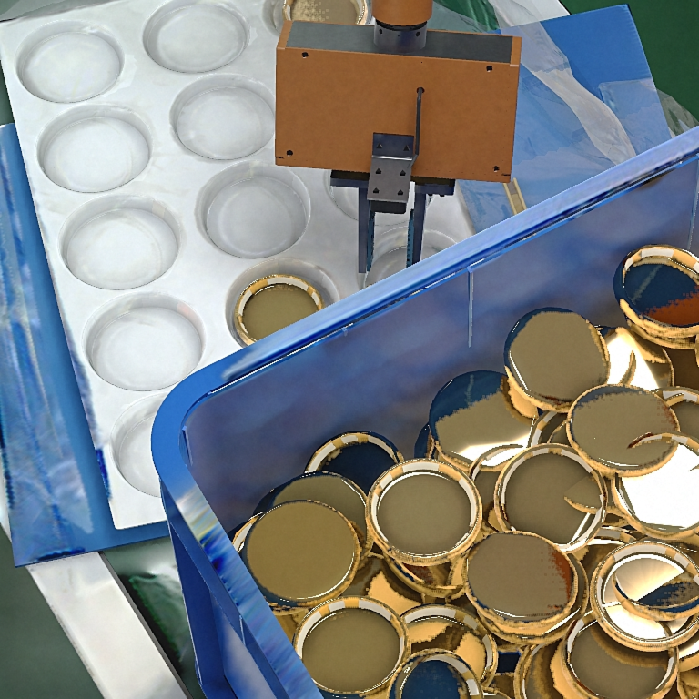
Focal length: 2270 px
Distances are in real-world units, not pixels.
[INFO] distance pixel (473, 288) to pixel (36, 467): 42 cm
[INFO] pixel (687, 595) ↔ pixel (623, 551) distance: 4 cm
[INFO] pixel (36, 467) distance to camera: 160 cm
